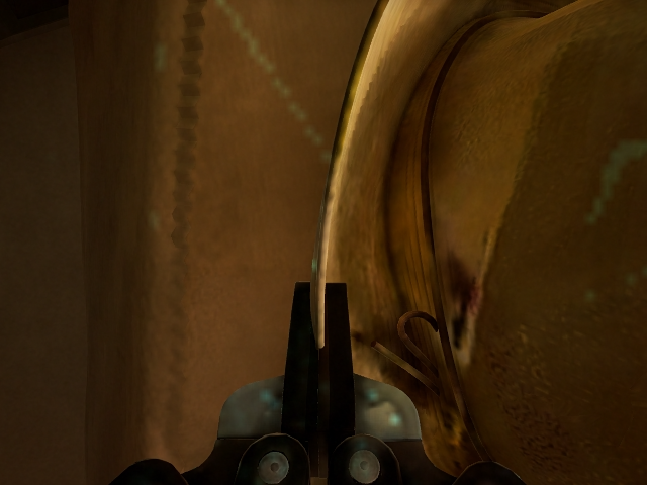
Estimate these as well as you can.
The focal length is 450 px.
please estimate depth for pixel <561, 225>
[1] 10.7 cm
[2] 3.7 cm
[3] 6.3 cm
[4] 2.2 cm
1
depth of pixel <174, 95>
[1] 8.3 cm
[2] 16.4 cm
2
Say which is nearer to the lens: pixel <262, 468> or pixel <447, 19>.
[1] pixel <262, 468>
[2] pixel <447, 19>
1
